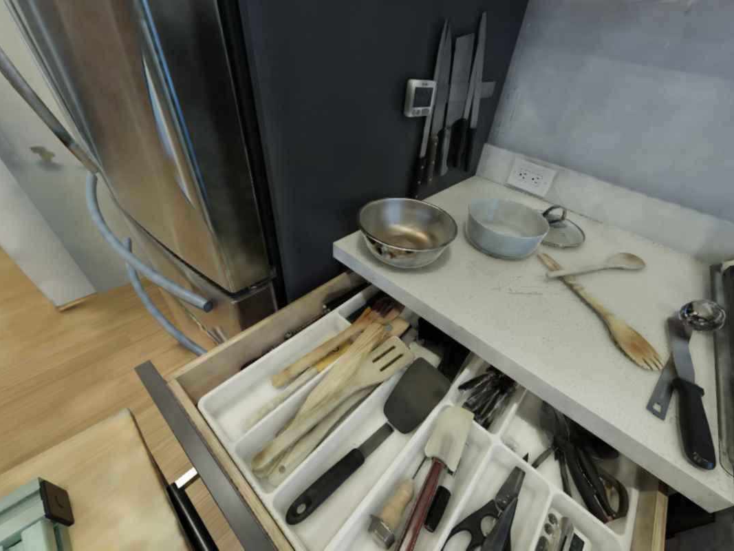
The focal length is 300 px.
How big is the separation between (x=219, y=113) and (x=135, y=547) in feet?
1.52

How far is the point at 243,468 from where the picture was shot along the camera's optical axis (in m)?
0.42

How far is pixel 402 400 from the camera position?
511mm

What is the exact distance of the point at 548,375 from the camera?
0.41m

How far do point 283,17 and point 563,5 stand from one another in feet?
2.39

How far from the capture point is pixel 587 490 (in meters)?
0.40

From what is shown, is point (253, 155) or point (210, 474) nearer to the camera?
point (210, 474)

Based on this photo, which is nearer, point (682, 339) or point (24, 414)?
point (682, 339)

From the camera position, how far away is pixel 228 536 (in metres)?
0.98

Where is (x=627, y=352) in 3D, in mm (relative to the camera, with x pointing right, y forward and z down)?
(417, 436, 123)

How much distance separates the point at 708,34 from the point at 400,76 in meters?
0.63

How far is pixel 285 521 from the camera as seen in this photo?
397 mm

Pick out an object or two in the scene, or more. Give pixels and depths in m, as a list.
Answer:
- spatula (444, 432): 0.458 m
- metal scoop (699, 320): 0.489 m
- turner (417, 383): 0.513 m
- black handled knife (692, 432): 0.334 m

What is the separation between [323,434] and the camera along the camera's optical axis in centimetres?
47.6

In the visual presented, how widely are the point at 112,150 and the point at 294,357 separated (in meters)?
0.47

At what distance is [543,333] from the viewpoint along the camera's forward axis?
0.47m

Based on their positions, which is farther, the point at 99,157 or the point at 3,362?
the point at 3,362

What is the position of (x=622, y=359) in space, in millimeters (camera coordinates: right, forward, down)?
(407, 435, 132)
